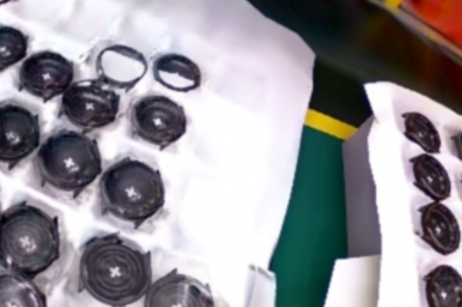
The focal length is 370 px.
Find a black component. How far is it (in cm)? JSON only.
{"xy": [123, 171], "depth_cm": 25.6}
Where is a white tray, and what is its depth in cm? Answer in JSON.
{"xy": [397, 295], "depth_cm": 19.6}
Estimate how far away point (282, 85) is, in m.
0.380
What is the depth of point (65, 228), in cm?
21.4
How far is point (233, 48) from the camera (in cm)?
38.1
